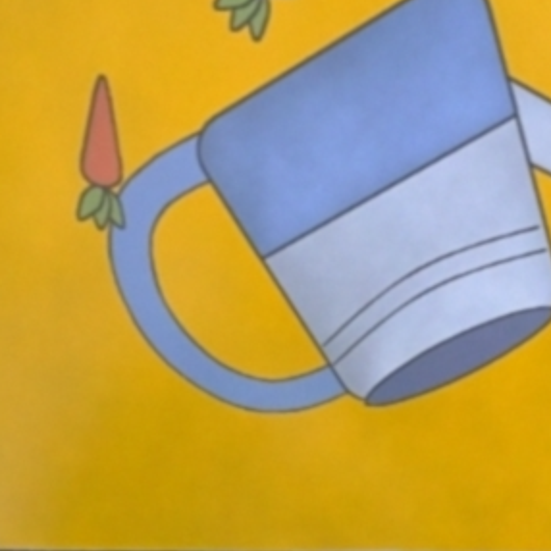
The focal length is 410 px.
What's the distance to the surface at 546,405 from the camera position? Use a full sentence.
The surface at 546,405 lies at roughly 0.056 m from the camera.
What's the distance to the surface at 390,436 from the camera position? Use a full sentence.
The surface at 390,436 lies at roughly 0.062 m from the camera.
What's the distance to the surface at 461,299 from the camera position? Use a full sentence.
The surface at 461,299 lies at roughly 0.053 m from the camera.
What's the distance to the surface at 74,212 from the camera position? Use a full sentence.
The surface at 74,212 lies at roughly 0.059 m from the camera.
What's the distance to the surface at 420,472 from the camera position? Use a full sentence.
The surface at 420,472 lies at roughly 0.064 m from the camera.
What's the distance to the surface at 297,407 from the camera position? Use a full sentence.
The surface at 297,407 lies at roughly 0.063 m from the camera.
